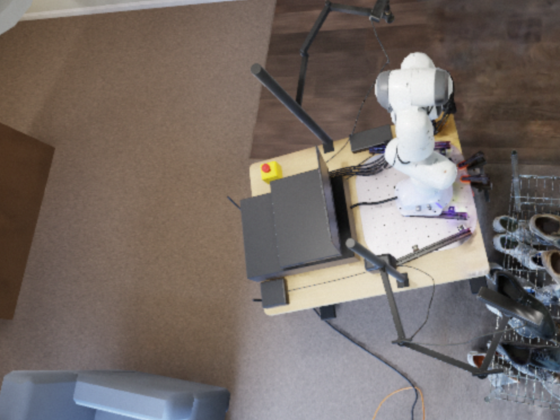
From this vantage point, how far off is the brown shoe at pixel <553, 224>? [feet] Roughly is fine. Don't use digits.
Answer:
seven feet
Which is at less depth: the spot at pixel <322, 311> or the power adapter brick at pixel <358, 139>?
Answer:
the power adapter brick at pixel <358, 139>
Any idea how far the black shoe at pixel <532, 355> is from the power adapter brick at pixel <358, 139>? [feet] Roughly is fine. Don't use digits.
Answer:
four feet
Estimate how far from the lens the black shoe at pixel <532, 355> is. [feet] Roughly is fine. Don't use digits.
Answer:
seven feet
